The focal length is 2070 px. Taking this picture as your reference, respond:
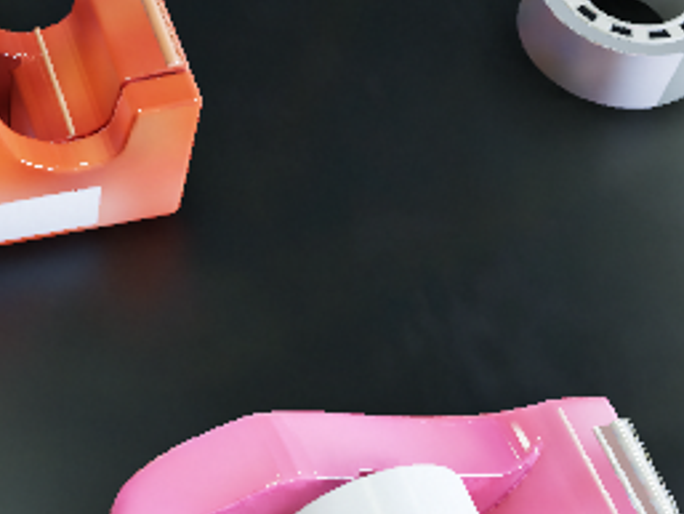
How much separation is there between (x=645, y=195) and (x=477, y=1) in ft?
0.20

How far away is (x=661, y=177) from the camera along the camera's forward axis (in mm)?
429

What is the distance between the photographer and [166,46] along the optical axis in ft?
1.25

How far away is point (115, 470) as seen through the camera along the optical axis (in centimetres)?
36.7

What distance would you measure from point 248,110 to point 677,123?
0.09 m

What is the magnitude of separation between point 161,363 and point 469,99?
0.10 meters

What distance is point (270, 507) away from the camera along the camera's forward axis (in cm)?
31.9

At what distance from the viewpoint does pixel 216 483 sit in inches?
12.44

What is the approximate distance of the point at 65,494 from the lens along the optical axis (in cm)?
36.3

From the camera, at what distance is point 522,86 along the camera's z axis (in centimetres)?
43.9

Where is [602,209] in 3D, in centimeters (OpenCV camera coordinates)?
(5.2, -1.0, 42.2)

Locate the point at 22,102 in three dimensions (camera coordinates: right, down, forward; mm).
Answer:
(-61, -30, 392)

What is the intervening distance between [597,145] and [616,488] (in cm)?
10.9

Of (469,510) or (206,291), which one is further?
(206,291)

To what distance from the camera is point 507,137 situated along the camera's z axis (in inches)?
16.92

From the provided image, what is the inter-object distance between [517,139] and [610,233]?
1.12 inches

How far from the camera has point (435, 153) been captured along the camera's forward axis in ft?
1.39

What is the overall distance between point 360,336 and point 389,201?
34 millimetres

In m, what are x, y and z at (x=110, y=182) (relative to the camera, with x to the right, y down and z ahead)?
(-0.044, -0.014, 0.387)
